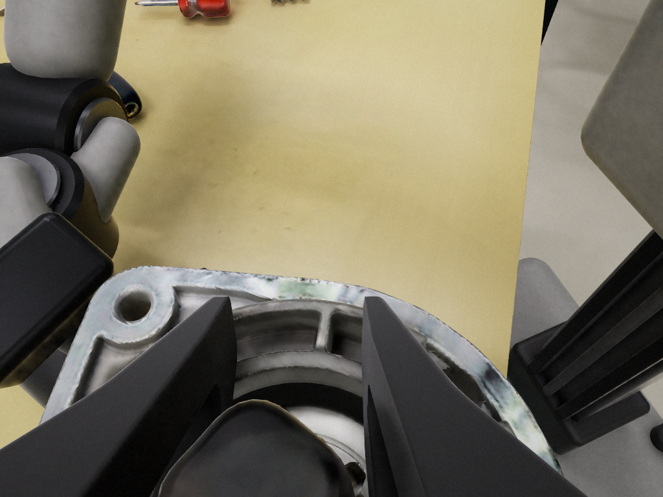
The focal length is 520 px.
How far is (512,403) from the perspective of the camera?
9.6cm

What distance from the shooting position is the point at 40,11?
24.9 cm

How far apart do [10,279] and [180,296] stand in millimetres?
44

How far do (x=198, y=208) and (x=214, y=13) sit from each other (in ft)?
0.68

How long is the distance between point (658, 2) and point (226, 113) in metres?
0.29

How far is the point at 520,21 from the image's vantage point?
0.46m

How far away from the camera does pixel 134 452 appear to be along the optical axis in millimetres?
49

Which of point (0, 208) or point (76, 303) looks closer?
point (76, 303)

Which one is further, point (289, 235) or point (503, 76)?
point (503, 76)

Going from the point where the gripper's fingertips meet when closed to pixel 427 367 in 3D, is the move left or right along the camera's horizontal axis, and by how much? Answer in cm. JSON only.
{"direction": "right", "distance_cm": 1.7}

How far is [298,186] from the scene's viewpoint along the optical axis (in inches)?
14.73

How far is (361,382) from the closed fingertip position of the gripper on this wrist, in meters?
0.02

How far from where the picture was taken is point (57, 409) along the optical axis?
0.10 metres

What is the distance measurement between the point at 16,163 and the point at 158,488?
0.653ft

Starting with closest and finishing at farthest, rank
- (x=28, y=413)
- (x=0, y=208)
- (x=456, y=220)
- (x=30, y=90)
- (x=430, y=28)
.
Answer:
(x=0, y=208) < (x=30, y=90) < (x=28, y=413) < (x=456, y=220) < (x=430, y=28)

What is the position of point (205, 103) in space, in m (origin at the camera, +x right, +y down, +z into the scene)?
(-0.102, -0.117, 0.420)

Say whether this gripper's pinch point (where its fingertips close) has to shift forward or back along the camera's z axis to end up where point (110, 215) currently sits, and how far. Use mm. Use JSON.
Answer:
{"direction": "forward", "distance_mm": 172}

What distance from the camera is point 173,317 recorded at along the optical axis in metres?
0.11

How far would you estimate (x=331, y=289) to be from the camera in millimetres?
108

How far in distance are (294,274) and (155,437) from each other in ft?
0.93

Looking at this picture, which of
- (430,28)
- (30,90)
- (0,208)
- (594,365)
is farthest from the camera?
(594,365)

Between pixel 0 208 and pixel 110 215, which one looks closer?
pixel 0 208

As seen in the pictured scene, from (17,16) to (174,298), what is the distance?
8.84 inches

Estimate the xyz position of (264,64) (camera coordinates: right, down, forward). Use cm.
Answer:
(-5.7, -15.7, 44.2)

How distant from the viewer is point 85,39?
260 millimetres

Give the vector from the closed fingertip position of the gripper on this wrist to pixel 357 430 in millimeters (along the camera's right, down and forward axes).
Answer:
(11, 22, 7)

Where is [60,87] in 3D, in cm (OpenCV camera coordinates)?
(-13.5, -8.0, 25.7)
